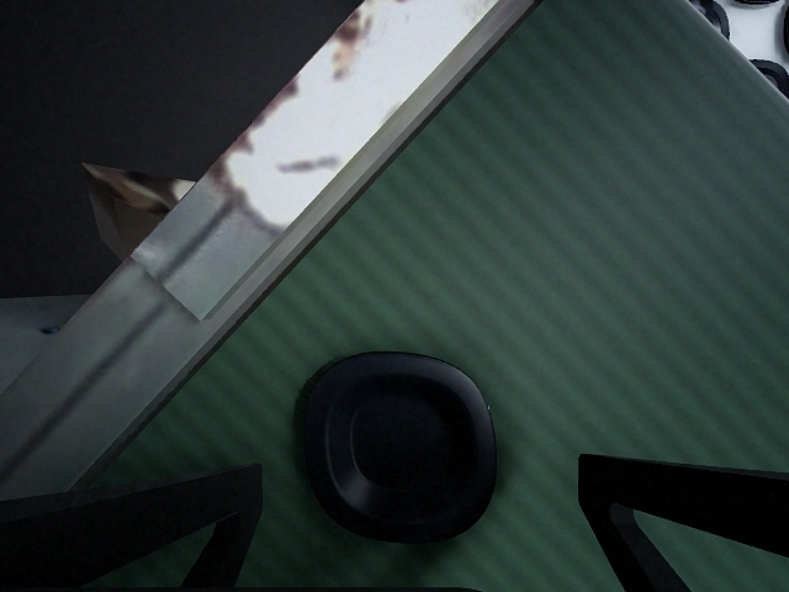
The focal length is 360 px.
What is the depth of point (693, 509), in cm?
6.3
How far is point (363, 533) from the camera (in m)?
0.12
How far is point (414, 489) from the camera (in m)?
0.12
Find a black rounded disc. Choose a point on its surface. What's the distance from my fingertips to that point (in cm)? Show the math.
Where the fingertips would meet: pixel (419, 482), depth ≈ 10.1 cm
Black rounded disc: pixel (413, 485), depth ≈ 12.0 cm
Forward = object depth - fingertip depth = 12.0 - 10.1 = 1.9 cm
Right of the fingertips ≈ -0.1 cm
Down from the fingertips ≈ 1.1 cm
Distance = √(forward² + right² + down²) = √(1.9² + (-0.1)² + 1.1²) = 2.2 cm
